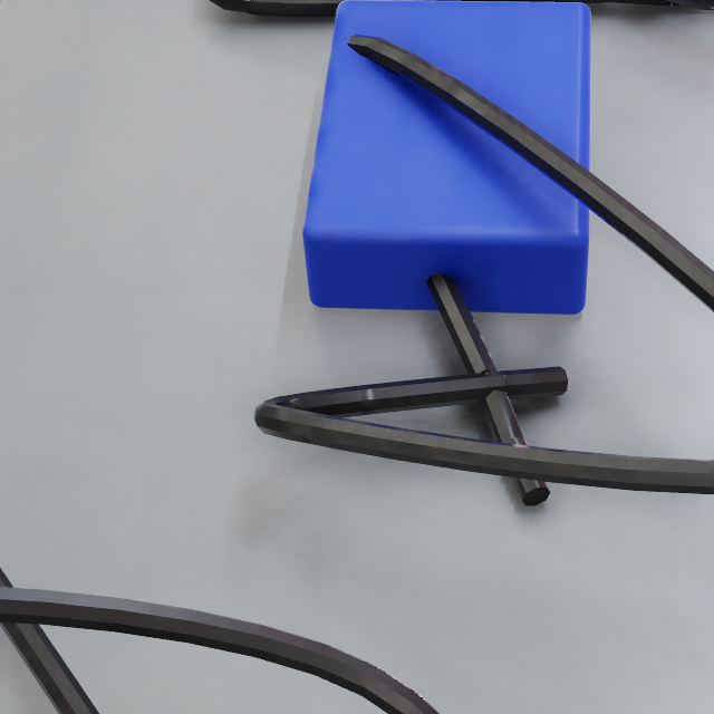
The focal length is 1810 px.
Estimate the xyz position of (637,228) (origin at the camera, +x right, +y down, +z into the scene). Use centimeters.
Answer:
(5.4, -2.5, 34.6)

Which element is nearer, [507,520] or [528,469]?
[528,469]

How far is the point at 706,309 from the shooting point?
390 millimetres

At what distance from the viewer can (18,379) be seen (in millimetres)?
388

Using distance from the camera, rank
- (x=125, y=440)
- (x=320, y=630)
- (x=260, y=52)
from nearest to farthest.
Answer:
(x=320, y=630) → (x=125, y=440) → (x=260, y=52)

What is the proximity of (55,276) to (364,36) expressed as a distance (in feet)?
0.293

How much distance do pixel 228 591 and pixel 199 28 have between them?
17.4 cm

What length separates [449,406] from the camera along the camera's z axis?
1.234 ft

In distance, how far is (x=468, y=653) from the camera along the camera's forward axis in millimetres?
337

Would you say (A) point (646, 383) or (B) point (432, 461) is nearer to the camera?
(B) point (432, 461)

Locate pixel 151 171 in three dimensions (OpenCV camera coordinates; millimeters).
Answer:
(-49, -44, 429)

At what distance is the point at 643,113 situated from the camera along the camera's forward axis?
43.3 centimetres

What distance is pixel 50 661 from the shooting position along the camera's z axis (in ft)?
1.070

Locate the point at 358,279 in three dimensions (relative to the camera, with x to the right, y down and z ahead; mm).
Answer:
(0, -17, 386)

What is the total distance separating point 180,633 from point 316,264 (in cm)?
10.5

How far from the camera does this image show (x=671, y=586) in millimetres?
344

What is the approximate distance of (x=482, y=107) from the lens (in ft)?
1.255

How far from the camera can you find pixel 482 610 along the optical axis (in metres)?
0.343

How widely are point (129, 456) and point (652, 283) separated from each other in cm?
11.9

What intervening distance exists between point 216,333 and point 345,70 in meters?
0.068

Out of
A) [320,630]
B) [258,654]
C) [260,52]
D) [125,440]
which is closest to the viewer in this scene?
[258,654]

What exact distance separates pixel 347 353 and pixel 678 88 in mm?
114
